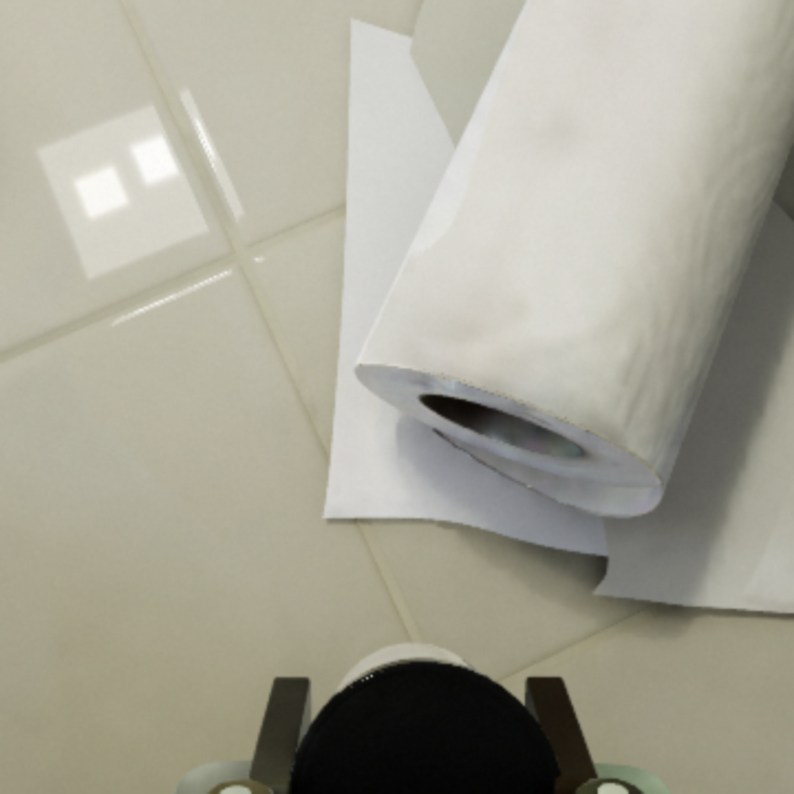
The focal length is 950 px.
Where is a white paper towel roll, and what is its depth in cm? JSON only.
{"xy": [669, 117], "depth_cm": 22.6}
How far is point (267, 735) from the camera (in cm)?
16.4
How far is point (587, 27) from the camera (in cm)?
23.7
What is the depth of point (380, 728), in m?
0.154
